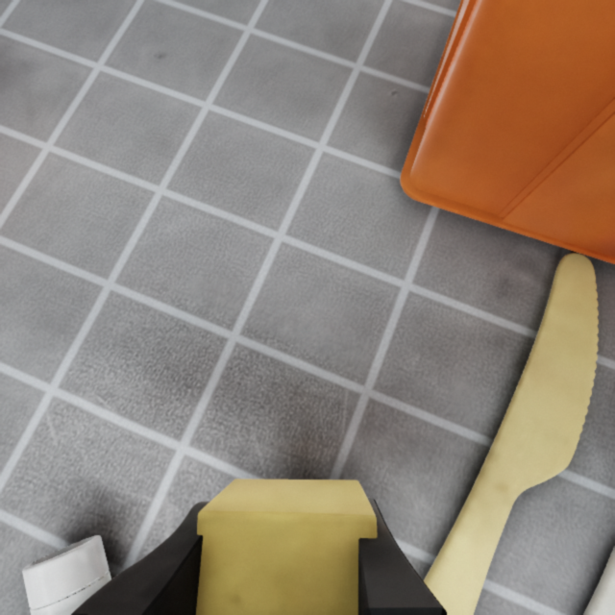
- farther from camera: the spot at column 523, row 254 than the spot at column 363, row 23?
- no
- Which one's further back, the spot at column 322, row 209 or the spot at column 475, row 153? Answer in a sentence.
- Measured from the camera, the farther of the spot at column 322, row 209 and the spot at column 475, row 153 is the spot at column 322, row 209.
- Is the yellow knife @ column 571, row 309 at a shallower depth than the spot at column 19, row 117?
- yes
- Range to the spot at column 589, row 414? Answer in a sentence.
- The camera's distance to the spot at column 589, row 414 comes out to 13.6 cm.
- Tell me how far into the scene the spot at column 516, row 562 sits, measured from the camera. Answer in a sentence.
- The range from the camera to the spot at column 516, row 562 is 12.6 cm.
